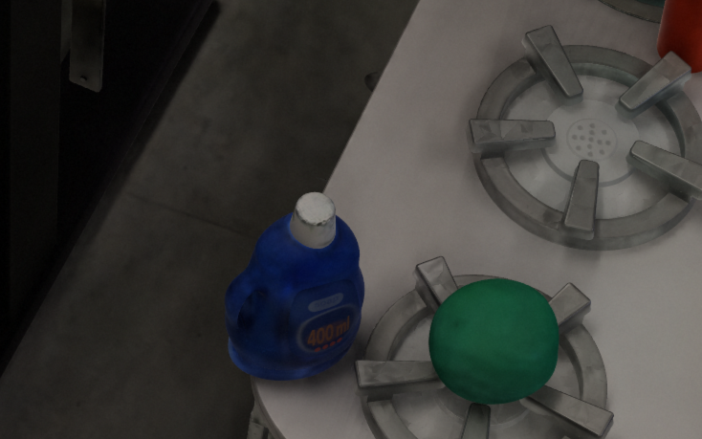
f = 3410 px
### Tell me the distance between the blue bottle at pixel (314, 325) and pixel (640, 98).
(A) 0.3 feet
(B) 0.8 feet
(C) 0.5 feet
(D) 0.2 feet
(B)

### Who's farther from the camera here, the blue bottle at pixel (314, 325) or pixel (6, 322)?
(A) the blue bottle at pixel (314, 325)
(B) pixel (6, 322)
(B)

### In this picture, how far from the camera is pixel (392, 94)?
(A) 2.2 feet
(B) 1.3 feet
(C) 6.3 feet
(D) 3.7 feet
(C)

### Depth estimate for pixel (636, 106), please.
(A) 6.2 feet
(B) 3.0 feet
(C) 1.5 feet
(A)

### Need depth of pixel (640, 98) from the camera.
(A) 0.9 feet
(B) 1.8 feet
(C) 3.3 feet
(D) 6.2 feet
(D)

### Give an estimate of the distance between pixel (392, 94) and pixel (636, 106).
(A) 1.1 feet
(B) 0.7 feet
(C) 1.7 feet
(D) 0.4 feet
(D)

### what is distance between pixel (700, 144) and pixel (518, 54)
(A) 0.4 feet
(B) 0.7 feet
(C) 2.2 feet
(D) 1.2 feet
(A)

